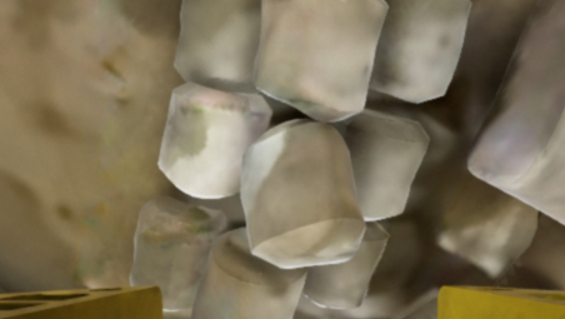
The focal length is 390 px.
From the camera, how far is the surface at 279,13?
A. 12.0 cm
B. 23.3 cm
A
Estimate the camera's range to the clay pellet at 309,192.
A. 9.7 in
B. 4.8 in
B
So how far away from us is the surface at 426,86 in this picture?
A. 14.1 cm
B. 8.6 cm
A
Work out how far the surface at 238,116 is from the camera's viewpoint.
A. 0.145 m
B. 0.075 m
A
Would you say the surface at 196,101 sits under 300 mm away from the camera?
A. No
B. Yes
B
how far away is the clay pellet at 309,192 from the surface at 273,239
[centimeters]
1.9 cm.
